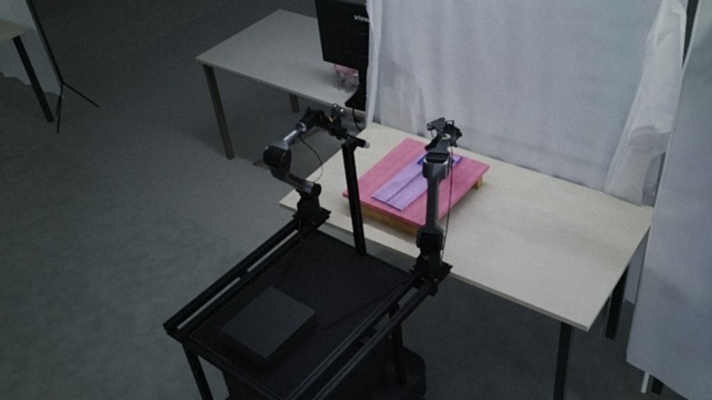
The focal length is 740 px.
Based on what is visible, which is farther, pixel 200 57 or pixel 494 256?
pixel 200 57

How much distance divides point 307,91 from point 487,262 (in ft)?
5.274

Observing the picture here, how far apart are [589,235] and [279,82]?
195.7 cm

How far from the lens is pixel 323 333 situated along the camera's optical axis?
262.3 centimetres

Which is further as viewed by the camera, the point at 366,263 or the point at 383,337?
the point at 366,263

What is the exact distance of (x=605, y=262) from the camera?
2.757 metres

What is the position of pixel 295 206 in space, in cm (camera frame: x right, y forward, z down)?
(-26.3, 320.8, 2.9)

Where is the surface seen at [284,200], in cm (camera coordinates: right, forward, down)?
(-31.2, 325.0, 0.2)

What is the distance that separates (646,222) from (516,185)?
1.781ft

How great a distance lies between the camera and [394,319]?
2.616 meters

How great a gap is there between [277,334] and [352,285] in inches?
15.12

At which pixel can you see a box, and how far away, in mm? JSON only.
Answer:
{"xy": [273, 338], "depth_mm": 2537}

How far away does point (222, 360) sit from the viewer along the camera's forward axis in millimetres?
2581

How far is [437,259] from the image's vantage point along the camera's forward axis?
2.720 metres

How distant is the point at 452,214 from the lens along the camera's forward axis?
306.3 cm

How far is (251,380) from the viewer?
250.3 cm

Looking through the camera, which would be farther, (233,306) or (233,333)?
(233,306)

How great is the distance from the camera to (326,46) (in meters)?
3.800
